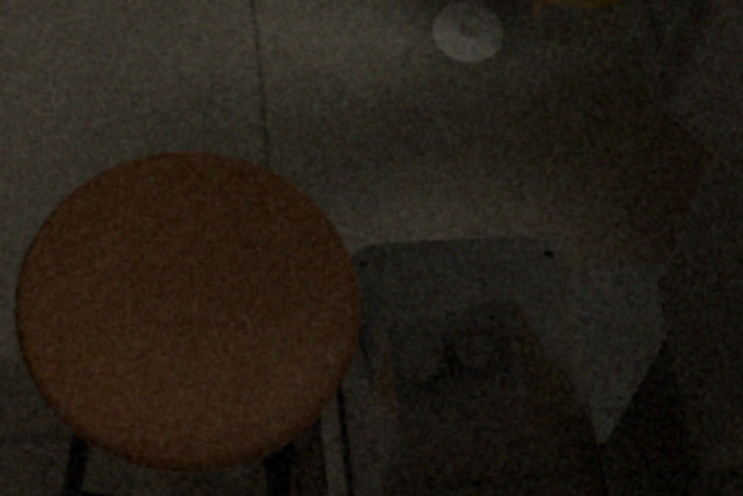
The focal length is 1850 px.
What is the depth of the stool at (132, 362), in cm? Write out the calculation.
True size ≈ 28.6 cm
Endpoints: (19, 350), (340, 386)
Apparent size = √((340 - 19)² + (386 - 350)²) = 323 px
Depth = focal length × true size / apparent size = 1850 × 28.6 / 323 = 163.8 cm
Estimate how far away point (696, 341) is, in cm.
142.6
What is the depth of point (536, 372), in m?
1.460
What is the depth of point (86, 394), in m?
1.620
